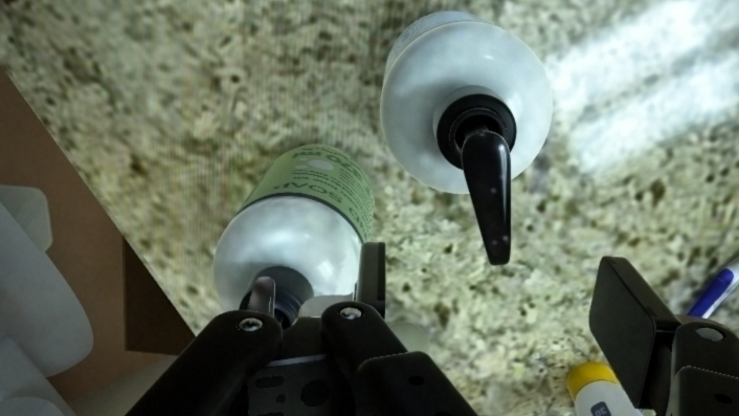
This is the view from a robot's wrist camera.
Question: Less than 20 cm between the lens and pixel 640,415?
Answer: No

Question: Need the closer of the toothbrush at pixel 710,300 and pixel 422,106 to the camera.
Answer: pixel 422,106

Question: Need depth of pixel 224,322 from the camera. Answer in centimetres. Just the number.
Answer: 11.7

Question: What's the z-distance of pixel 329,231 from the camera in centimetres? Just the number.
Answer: 25.6

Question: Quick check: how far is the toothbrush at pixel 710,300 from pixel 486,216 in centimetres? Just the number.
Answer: 26.7

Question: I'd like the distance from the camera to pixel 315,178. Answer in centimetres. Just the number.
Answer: 29.5

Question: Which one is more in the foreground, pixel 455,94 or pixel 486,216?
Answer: pixel 486,216

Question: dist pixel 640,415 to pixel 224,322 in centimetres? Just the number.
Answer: 31.7

